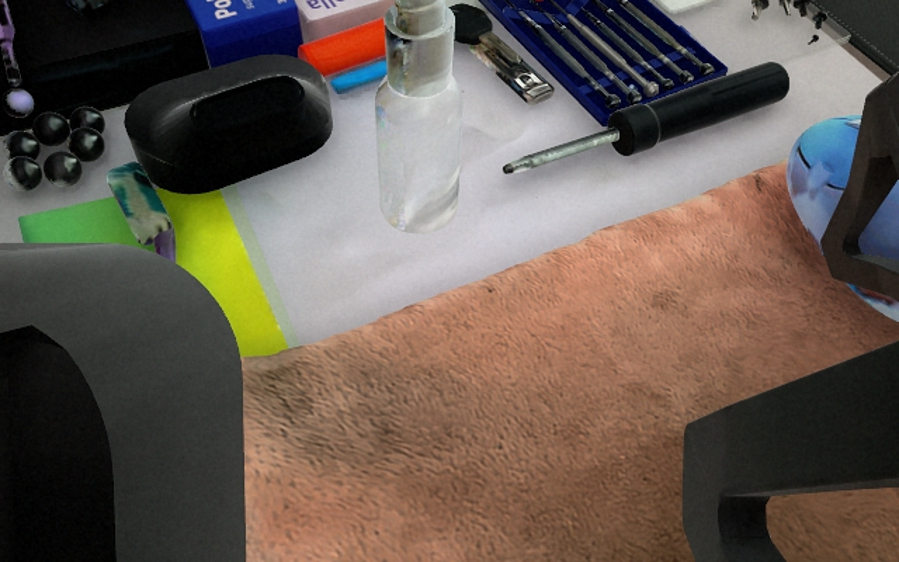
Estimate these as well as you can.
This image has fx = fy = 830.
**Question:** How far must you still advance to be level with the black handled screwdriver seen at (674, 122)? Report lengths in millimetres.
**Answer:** 223 millimetres

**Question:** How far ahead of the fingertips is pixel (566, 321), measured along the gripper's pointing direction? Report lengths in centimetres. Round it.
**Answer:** 16 centimetres

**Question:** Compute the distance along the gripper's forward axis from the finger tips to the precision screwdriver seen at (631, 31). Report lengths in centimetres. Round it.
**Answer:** 28 centimetres

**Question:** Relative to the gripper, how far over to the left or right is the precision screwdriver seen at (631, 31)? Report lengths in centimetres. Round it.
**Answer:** right by 10 centimetres

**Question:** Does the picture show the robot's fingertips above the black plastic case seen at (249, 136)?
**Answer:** no

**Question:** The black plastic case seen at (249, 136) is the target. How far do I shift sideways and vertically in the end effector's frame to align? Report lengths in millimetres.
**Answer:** left by 56 millimetres, then up by 62 millimetres

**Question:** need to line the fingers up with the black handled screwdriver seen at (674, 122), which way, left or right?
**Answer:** right

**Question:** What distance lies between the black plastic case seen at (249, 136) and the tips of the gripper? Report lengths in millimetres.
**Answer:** 196 millimetres

